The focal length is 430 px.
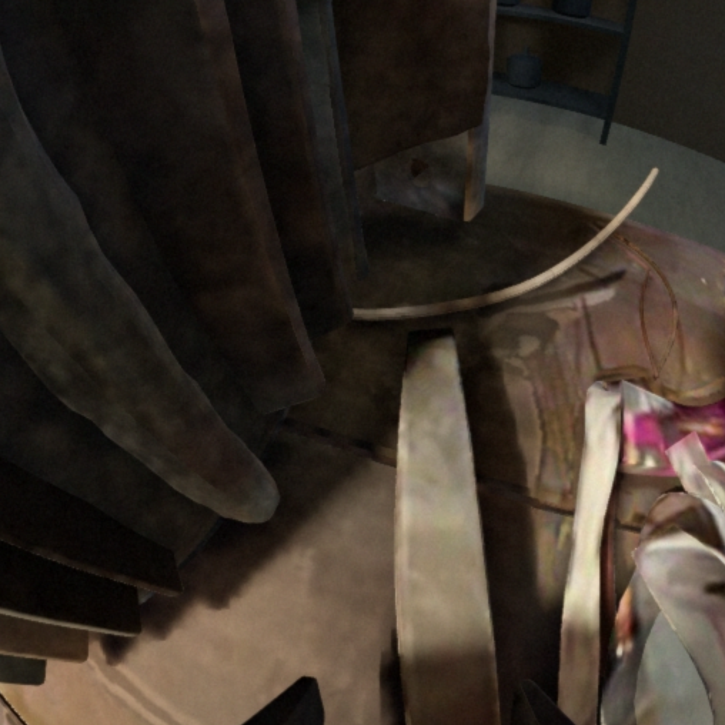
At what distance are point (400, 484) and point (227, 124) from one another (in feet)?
0.251

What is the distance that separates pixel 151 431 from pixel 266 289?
0.033 metres

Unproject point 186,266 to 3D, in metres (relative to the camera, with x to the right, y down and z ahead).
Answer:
(-0.032, -0.018, 0.074)

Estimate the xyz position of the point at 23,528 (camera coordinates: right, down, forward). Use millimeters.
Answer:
(-56, 24, 51)

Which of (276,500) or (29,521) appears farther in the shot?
(276,500)

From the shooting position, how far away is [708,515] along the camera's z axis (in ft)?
0.278

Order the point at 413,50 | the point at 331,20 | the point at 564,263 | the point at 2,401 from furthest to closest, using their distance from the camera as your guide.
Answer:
the point at 564,263 → the point at 413,50 → the point at 331,20 → the point at 2,401

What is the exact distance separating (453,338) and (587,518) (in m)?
0.061

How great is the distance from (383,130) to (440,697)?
144 mm

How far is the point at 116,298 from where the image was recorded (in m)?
0.055

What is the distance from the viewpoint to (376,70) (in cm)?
9.9

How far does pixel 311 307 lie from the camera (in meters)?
0.116

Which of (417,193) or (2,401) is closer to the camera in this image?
(2,401)

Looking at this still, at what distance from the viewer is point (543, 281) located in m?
0.157

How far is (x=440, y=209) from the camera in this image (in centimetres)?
17.0

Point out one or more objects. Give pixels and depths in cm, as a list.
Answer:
- magenta-pink strip (644,440): 10.6 cm
- flat tan strip (441,573): 8.0 cm

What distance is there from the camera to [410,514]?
0.286 feet

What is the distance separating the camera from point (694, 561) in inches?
2.95
